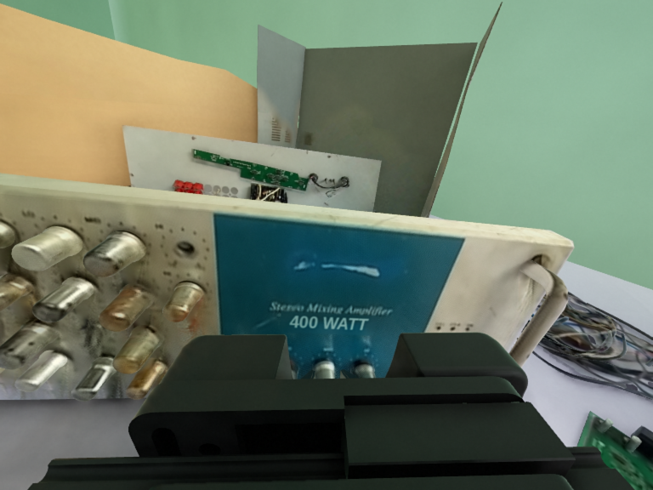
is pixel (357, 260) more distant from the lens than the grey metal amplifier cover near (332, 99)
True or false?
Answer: False
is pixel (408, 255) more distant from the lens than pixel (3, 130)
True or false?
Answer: False
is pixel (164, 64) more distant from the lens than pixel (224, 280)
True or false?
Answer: True
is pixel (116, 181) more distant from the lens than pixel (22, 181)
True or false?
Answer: True
